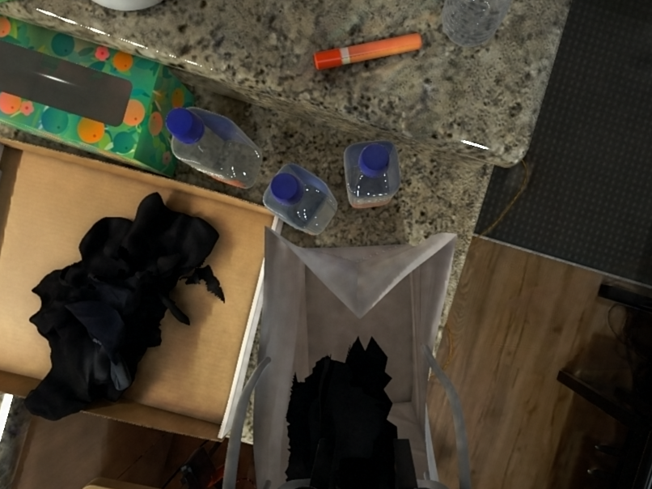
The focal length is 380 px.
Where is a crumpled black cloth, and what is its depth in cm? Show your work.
Location: (143, 233)
Endpoints: (83, 237), (212, 249)
Apparent size = sqrt((212 - 83)^2 + (249 - 237)^2) = 130 px
Real size ≈ 17.3 cm
Distance from the camera = focal length * real size / apparent size = 380 * 17.3 / 130 = 50.6 cm
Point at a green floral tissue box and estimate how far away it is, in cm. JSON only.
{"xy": [43, 61], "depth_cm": 44.3}
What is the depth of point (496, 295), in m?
1.419
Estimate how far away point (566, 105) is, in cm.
140.3
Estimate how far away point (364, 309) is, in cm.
22.3
